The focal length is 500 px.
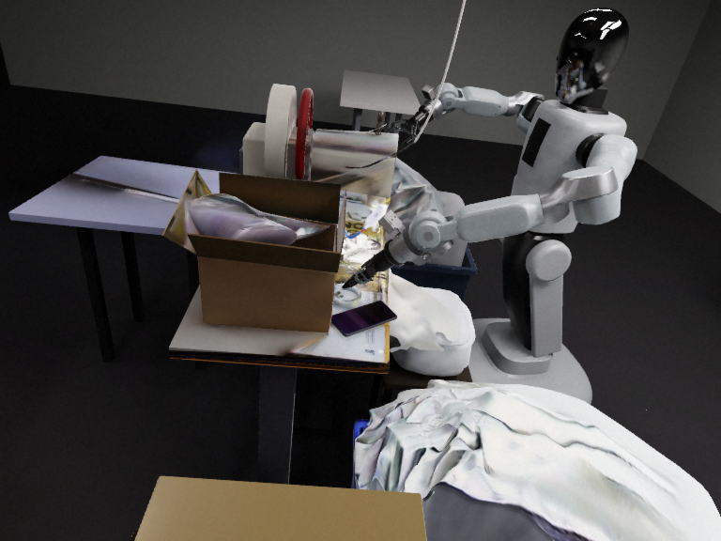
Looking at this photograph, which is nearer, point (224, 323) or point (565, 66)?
point (224, 323)

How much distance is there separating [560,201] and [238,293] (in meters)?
0.732

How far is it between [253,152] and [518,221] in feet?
2.337

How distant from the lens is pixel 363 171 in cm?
137.2

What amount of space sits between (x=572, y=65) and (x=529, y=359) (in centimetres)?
101.9

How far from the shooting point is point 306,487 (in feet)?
2.035

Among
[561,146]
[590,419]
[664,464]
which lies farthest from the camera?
[561,146]

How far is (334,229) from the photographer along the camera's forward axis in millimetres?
1294

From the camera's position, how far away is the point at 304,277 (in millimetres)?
1113

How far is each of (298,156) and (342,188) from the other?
0.165m

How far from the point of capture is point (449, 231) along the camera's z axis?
1.099 metres

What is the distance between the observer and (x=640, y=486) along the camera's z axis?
1.024 meters

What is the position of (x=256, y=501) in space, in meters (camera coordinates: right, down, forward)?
(-0.125, 0.278, 0.597)

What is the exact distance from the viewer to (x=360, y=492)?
0.624 meters

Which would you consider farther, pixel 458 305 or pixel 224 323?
pixel 458 305

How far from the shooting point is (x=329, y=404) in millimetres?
1932

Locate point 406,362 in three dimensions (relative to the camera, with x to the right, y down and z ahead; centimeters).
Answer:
(14.1, 28.4, 153.5)
